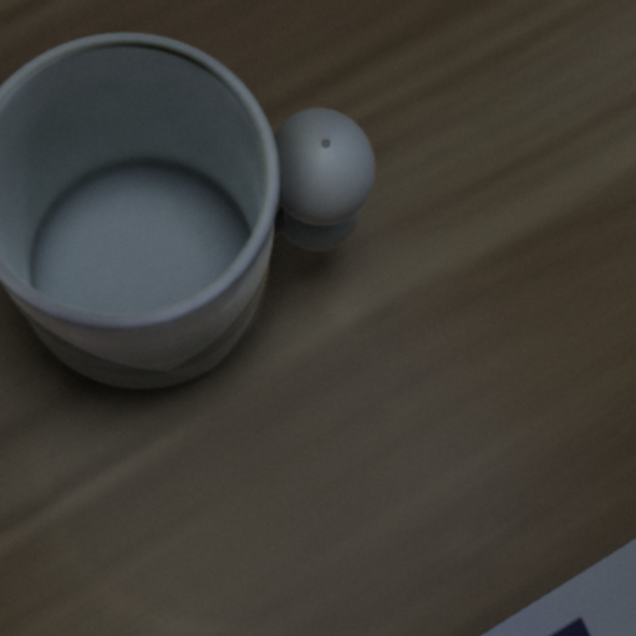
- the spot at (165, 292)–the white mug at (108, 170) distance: 5.2 cm.
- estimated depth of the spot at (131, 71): 29.6 cm.
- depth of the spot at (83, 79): 29.5 cm.
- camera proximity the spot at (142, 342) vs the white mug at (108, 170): The spot at (142, 342).
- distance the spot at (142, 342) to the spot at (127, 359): 2.0 cm.
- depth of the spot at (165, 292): 35.3 cm.
